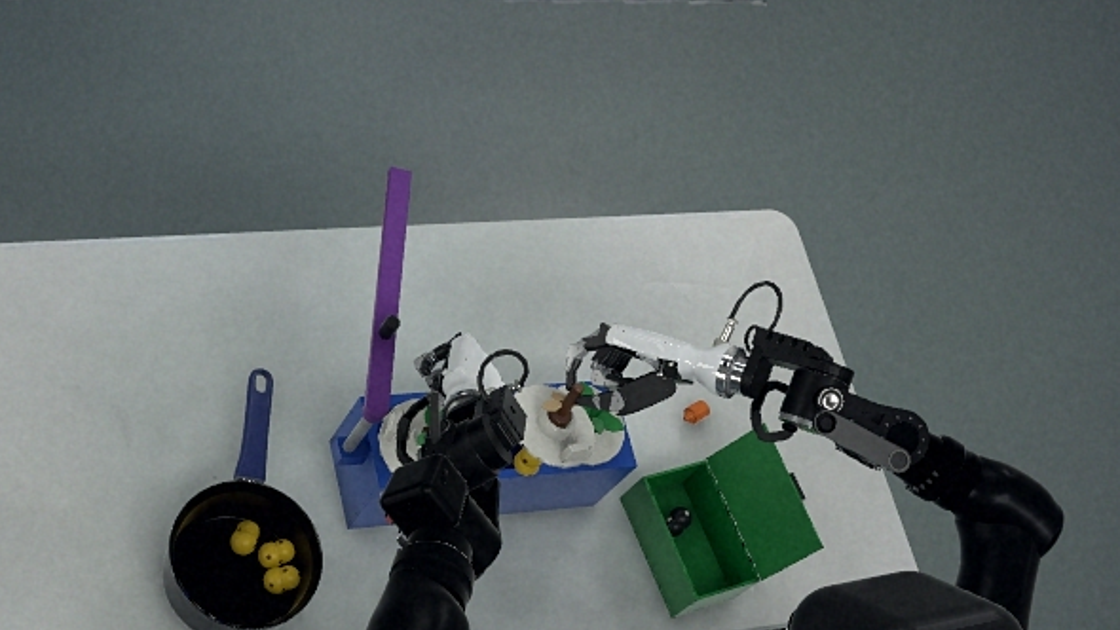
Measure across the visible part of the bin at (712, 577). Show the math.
True span ≈ 20.9 cm
Opposite edges: (645, 555), (801, 488)
Span in pixels = √((801 − 645)² + (555 − 488)²) = 170 px
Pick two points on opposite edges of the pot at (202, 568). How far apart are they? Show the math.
True span ≈ 14.7 cm
Opposite edges: (205, 488), (322, 548)
Span in pixels = √((322 − 205)² + (548 − 488)²) = 131 px
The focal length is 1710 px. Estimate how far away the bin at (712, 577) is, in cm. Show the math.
Distance = focal length × true span ÷ span in pixels = 1710 × 20.9 ÷ 170 = 210.2 cm
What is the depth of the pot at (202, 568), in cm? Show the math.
Distance = focal length × true span ÷ span in pixels = 1710 × 14.7 ÷ 131 = 191.9 cm
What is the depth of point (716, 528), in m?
2.143
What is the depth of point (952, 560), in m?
3.201
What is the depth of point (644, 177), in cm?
338.7
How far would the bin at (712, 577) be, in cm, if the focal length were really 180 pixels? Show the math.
Distance = focal length × true span ÷ span in pixels = 180 × 20.9 ÷ 170 = 22.1 cm
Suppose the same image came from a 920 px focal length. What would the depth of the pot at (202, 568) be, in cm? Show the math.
Distance = focal length × true span ÷ span in pixels = 920 × 14.7 ÷ 131 = 103.2 cm
